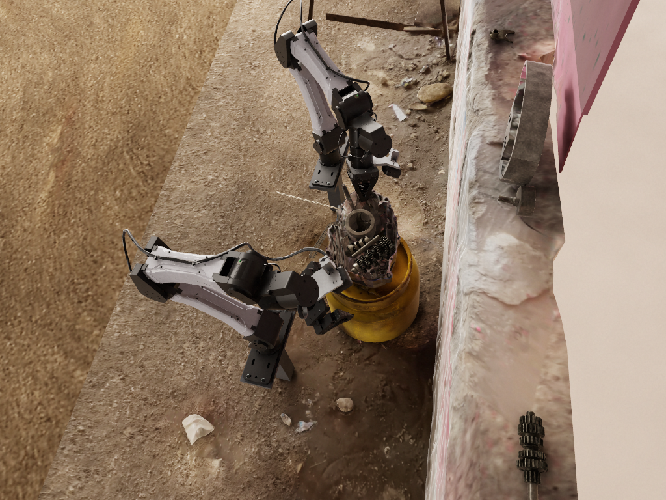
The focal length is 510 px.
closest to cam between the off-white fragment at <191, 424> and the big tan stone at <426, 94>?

off-white fragment

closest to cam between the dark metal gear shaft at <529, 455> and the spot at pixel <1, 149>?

dark metal gear shaft at <529, 455>

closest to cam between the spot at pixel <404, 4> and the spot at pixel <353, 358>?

spot at pixel <353, 358>

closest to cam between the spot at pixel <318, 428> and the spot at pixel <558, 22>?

spot at pixel <558, 22>

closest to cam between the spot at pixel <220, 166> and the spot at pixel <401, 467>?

spot at pixel <401, 467>

